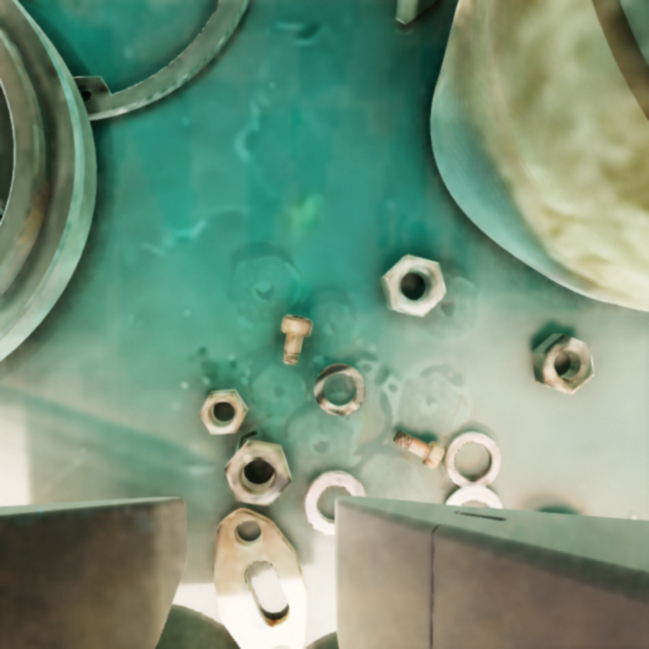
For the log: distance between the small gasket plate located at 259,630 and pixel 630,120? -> 11.5cm.
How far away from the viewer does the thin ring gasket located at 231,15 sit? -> 11.7cm.
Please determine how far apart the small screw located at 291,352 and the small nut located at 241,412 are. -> 1.6cm.
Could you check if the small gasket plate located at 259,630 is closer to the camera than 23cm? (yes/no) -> Yes.
